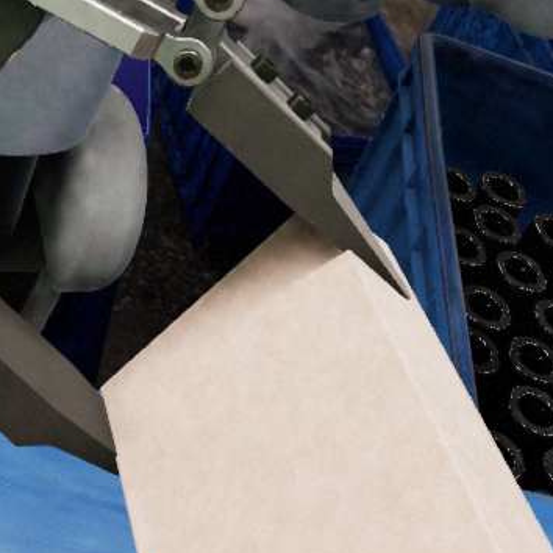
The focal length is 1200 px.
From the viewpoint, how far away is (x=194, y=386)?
244mm

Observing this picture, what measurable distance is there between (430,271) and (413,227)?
63 millimetres

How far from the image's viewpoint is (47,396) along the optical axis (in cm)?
24.4

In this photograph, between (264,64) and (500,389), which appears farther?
(500,389)

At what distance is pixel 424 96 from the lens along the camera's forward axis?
103.9 centimetres

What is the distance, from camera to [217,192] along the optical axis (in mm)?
2130

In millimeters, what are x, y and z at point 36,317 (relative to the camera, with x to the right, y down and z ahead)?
(-164, 28, 819)

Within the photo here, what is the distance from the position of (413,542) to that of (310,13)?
2.665 feet

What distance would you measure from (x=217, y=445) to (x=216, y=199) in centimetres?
191.4

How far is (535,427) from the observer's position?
0.869m

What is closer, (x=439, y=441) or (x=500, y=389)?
(x=439, y=441)

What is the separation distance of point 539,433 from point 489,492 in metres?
0.693

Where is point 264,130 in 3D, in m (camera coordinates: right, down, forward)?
(-0.002, -0.027, 0.221)

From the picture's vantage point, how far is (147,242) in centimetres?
215.1

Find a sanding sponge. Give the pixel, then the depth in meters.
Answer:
[244, 445], 0.226 meters

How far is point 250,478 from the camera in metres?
0.221

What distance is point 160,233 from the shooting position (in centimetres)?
218.2

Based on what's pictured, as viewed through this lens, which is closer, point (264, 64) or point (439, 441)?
point (439, 441)
